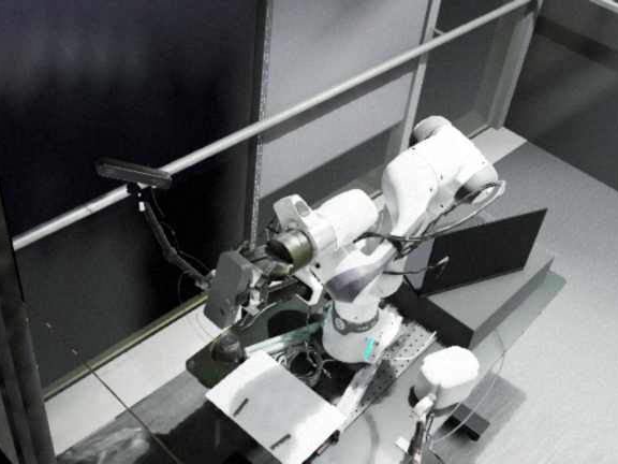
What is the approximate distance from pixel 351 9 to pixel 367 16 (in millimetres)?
118

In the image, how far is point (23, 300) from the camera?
2.044 meters

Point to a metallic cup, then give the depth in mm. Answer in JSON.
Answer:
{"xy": [231, 339], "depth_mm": 2122}

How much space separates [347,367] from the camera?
215.4 cm

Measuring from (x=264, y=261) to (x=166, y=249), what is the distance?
659 millimetres

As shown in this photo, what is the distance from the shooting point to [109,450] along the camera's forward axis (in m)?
2.746

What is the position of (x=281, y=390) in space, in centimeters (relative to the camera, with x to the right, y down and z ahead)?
(-6.9, 40.0, 202.7)

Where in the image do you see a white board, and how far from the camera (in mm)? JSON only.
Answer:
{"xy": [288, 437], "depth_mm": 1930}

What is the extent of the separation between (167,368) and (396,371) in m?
1.157

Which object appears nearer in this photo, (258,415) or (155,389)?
(258,415)

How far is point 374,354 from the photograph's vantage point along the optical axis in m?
2.137

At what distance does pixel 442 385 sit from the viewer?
201.1 cm

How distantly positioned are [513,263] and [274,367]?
0.756m

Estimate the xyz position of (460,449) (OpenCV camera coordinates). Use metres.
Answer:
(0.547, 0.783, 2.891)

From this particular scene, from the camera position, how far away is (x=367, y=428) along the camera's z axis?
80.03 inches

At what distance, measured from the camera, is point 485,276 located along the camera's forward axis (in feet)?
7.475

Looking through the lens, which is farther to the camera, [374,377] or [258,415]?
[374,377]

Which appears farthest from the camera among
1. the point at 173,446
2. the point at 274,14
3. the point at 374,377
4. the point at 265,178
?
the point at 265,178

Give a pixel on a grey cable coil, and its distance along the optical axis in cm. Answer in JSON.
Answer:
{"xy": [287, 361], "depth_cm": 214.2}

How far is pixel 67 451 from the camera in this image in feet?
8.944
